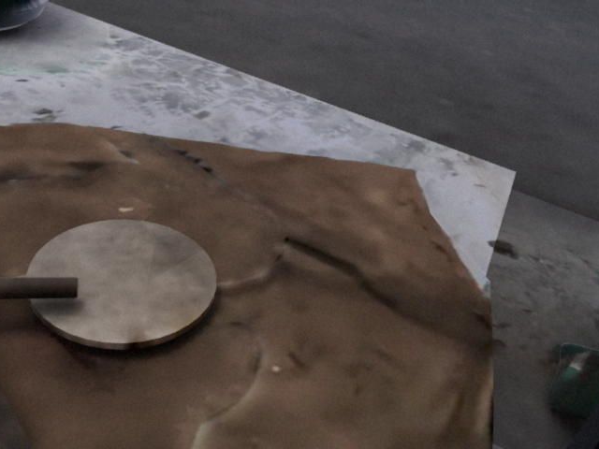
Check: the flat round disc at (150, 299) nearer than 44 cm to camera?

Yes.

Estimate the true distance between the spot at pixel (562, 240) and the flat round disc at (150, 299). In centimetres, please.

Approximately 128.2 cm.

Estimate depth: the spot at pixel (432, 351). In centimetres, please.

Approximately 23.6 cm.

